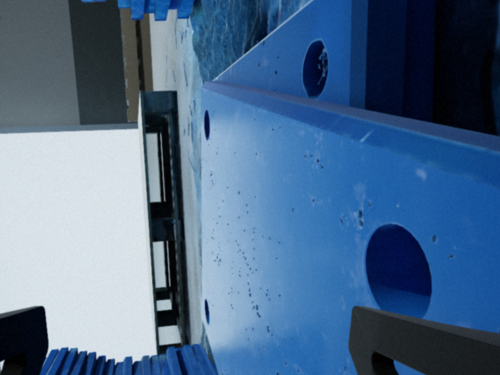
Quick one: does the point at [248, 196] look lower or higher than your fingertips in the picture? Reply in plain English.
In the picture, the point at [248, 196] appears higher than the fingertips.
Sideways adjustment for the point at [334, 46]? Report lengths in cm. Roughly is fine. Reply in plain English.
The arm's lateral step to align the jaws with the point at [334, 46] is 8 centimetres to the right.
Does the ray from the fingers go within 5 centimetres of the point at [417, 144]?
no
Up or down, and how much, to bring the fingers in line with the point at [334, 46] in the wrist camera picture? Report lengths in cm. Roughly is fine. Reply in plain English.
In the end effector frame, the vertical misalignment between the approach axis and the point at [334, 46] is 10 centimetres up.
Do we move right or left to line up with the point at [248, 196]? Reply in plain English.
Relative to the end effector, the point at [248, 196] falls on the right.
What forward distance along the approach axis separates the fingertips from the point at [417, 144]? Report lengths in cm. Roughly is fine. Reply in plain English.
The approach depth from the fingertips to the point at [417, 144] is about 4 centimetres.
